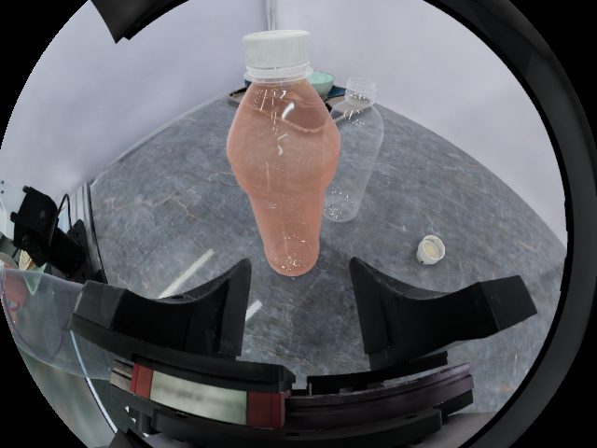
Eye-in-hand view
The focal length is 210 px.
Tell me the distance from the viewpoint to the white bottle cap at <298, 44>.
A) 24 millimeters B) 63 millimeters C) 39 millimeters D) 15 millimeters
B
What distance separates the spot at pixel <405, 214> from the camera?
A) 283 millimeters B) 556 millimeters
A
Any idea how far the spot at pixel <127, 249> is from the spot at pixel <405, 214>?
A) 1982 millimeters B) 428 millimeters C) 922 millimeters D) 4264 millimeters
B
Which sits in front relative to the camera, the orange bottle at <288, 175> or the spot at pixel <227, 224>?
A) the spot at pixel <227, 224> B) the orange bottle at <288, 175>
B
